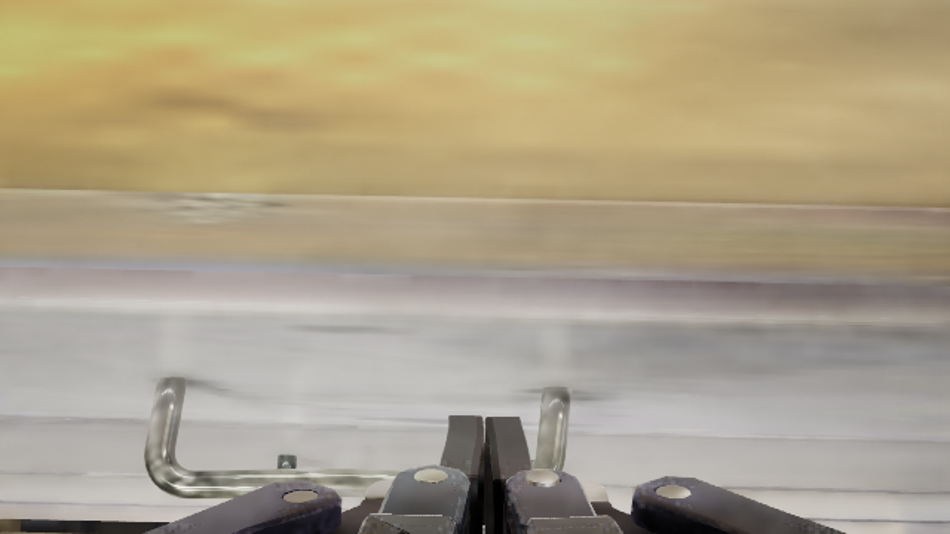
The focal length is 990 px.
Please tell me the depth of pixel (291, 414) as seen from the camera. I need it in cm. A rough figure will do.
31
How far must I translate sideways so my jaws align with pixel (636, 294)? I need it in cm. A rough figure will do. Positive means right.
3
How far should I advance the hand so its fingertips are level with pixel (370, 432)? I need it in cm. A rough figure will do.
14
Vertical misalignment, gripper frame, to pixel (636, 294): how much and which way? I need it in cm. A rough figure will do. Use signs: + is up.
3
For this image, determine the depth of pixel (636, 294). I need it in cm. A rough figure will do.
20
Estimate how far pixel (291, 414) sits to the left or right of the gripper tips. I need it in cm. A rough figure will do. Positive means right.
-6
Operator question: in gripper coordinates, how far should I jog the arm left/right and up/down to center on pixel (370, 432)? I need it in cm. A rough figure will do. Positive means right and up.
(-4, -4)
